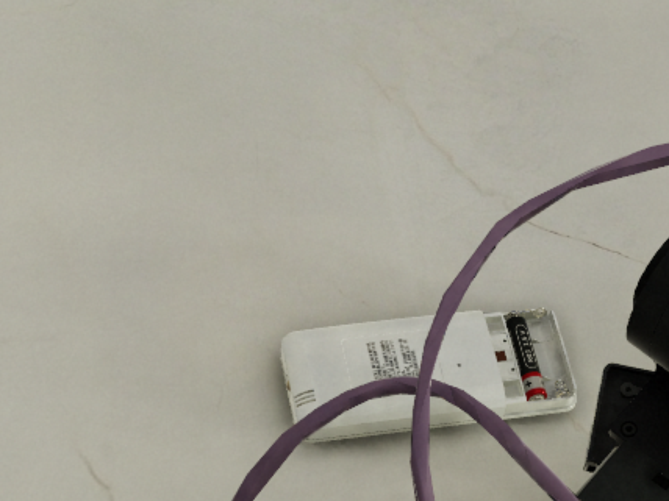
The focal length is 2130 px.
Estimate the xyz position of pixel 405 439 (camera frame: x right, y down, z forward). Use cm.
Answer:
(3.2, 8.5, 96.1)

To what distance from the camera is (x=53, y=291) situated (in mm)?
1000

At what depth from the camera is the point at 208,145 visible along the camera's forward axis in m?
1.060

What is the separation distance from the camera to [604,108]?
1.091 meters

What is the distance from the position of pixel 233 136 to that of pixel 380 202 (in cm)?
8.2

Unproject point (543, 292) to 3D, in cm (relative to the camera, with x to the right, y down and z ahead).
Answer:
(10.0, 2.0, 101.6)

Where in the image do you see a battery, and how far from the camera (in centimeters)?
[522, 348], 97.7 centimeters

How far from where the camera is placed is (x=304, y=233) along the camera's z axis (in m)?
1.030

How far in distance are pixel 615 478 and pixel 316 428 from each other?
0.338 feet

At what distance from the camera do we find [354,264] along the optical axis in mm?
1020

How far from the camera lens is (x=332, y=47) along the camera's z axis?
3.627 ft

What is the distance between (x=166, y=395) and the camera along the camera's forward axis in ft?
3.176

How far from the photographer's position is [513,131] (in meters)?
1.078

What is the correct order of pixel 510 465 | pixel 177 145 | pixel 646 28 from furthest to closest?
pixel 646 28 → pixel 177 145 → pixel 510 465

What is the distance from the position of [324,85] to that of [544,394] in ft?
0.718

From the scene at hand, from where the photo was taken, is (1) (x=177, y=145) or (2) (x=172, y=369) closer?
(2) (x=172, y=369)

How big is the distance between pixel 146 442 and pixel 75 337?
66 millimetres

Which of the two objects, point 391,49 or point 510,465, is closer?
point 510,465
